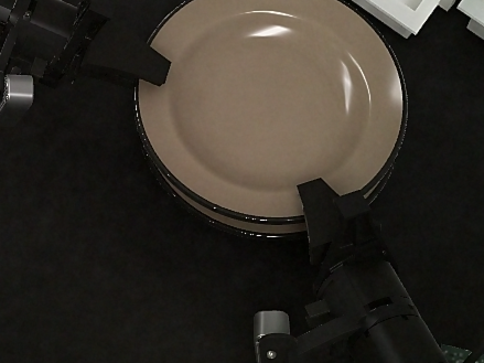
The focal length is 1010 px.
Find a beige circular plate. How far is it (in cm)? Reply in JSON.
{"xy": [229, 110], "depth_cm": 87.2}
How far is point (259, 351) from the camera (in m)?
0.717
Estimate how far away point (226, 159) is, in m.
0.849
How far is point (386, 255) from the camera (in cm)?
73.5
